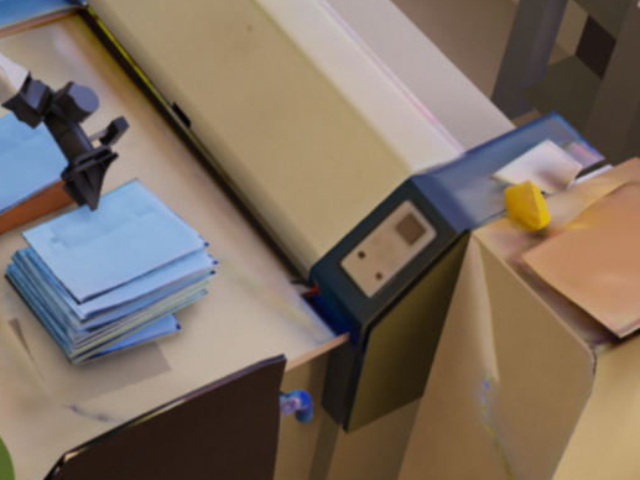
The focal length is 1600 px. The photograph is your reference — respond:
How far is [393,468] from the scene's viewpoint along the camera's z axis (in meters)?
3.830

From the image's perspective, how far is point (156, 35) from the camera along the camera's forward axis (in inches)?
133.71

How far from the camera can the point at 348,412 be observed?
3195 millimetres

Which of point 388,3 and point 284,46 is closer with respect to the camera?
point 284,46

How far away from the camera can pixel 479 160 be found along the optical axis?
10.142 ft

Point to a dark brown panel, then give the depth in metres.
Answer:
[190,463], 2.798 metres

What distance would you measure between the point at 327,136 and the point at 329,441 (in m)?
0.769

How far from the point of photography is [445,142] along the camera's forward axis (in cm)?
311.2

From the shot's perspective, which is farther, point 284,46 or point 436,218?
point 284,46

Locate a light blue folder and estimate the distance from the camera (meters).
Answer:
(135, 225), 2.996 meters

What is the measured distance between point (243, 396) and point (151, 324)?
300 millimetres

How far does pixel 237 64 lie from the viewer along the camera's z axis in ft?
10.782

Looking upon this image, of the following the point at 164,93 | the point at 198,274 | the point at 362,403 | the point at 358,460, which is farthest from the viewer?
the point at 358,460

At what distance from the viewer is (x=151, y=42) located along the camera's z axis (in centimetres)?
339.6

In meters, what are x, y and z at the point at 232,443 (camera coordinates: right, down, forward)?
(-0.157, 0.364, 2.842)

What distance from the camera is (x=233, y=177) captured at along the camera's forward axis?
10.692 ft

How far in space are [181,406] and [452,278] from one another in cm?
65.1

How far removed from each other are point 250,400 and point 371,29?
105.2 cm

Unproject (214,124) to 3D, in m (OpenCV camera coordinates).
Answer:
(-0.216, -0.237, 3.270)
